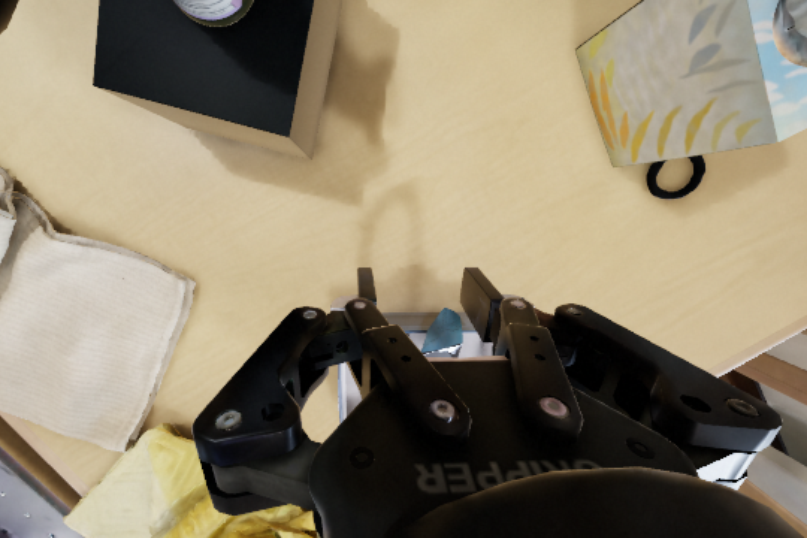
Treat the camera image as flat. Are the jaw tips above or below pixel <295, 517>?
Above.
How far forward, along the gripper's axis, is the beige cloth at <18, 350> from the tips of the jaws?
Approx. 12.7 centimeters.
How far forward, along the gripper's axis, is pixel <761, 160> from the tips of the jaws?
Approx. 17.4 centimeters.
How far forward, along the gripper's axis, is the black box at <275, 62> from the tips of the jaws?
Approx. 7.6 centimeters.
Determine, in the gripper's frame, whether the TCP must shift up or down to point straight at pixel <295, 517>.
Down.
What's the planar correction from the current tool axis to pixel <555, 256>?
17.7 centimeters right, 4.8 centimeters down.
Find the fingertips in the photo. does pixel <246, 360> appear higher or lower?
Lower.
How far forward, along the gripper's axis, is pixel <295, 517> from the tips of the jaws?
Approx. 7.0 centimeters.
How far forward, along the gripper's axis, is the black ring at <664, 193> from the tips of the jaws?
Approx. 15.9 centimeters.
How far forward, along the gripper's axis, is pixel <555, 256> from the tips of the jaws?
Approx. 15.4 centimeters.
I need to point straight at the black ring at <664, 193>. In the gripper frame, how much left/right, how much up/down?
27.5 centimeters right, 1.6 centimeters up.
